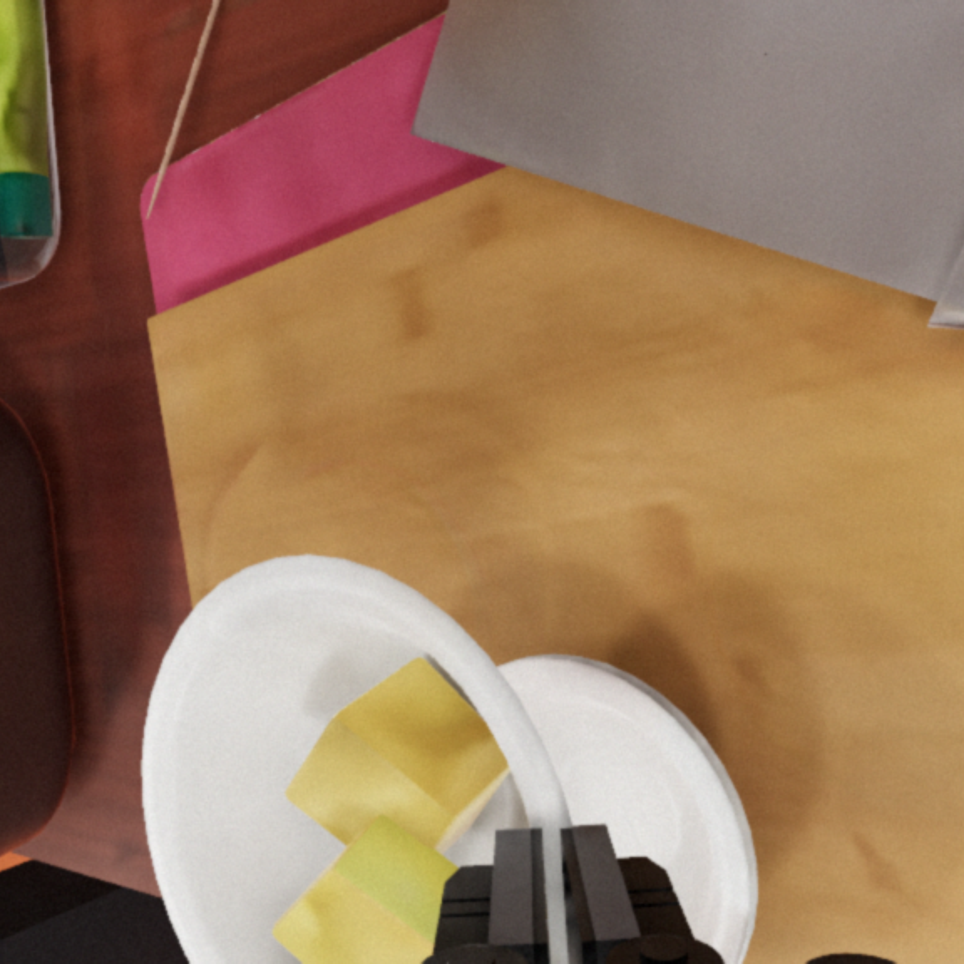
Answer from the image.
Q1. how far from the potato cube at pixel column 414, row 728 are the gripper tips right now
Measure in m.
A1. ~0.041 m

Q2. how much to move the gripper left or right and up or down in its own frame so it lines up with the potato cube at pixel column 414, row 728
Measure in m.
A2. 0.022 m left, 0.017 m up

